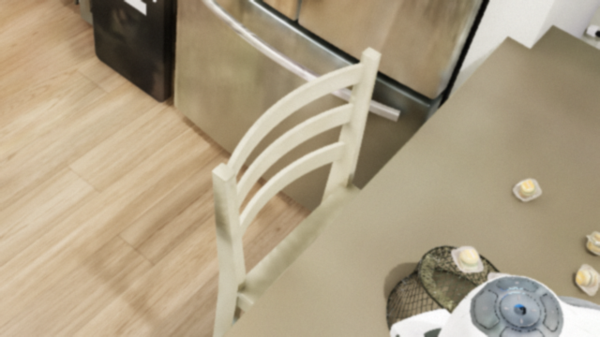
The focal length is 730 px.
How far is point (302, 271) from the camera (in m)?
1.111
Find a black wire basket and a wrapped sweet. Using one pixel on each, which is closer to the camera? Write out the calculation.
Black wire basket: pixel (419, 269), depth ≈ 101.3 cm
Wrapped sweet: pixel (585, 277), depth ≈ 114.7 cm
Depths: 101.3 < 114.7
Answer: black wire basket
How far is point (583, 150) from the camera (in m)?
1.375
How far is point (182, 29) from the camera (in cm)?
219.3
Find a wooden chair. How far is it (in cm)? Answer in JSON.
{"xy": [231, 229], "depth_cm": 124.9}
